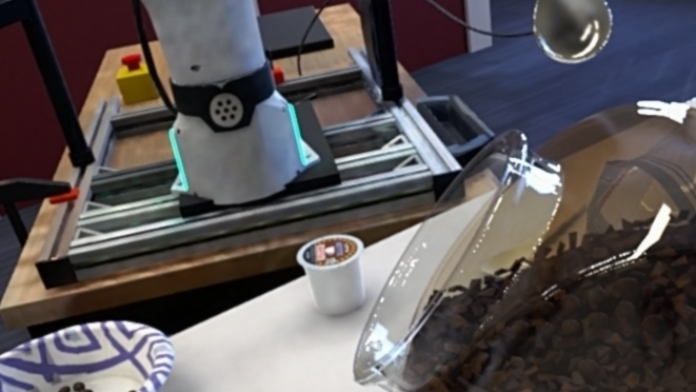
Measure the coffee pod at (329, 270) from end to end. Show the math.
Real span ≈ 6.0 cm
Endpoints: (329, 236), (331, 313)
Span in pixels = √((331 − 329)² + (313 − 236)²) = 77 px
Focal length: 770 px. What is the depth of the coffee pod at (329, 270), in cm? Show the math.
Distance = focal length × real span / span in pixels = 770 × 6.0 / 77 = 60.0 cm
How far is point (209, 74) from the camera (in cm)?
83.8
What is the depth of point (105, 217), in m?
0.953
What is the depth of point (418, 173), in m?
0.942
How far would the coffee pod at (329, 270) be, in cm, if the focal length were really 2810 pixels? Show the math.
Distance = focal length × real span / span in pixels = 2810 × 6.0 / 77 = 219.0 cm
